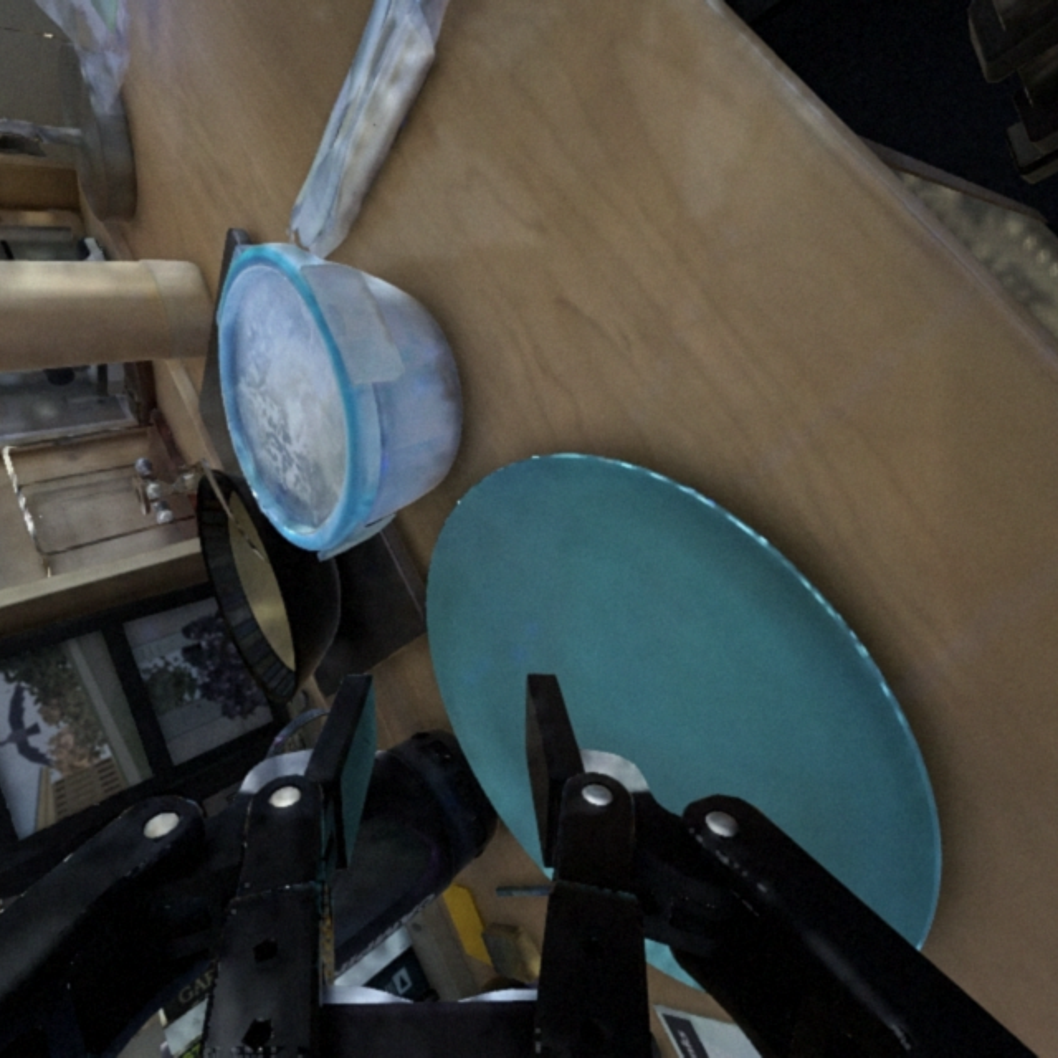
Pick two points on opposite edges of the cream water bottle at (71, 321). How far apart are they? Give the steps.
Real span ≈ 9.2 cm
Edges: (71, 261), (72, 366)
Apparent span = √((72 − 71)² + (366 − 261)²) = 105 px
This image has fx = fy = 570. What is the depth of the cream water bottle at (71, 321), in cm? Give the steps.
Distance from the camera = focal length × real span / apparent span = 570 × 9.2 / 105 = 49.9 cm
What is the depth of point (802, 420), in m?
0.19
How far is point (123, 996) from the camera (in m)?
0.09
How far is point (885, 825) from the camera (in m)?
0.19
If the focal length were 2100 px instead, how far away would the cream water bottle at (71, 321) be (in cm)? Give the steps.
Distance from the camera = focal length × real span / apparent span = 2100 × 9.2 / 105 = 184.0 cm
